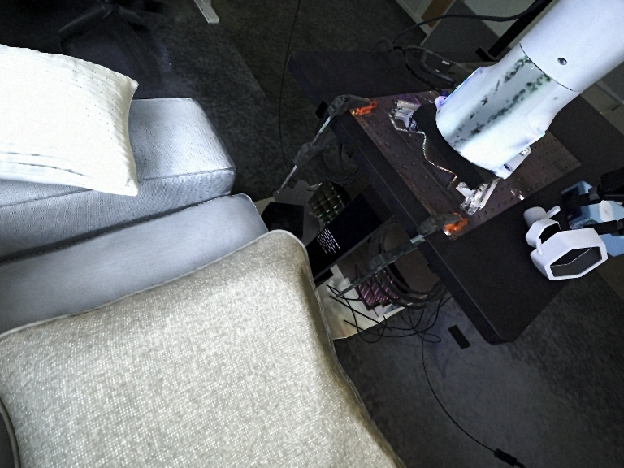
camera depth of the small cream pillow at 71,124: 464 mm
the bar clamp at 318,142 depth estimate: 600 mm
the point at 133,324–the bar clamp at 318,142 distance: 437 mm
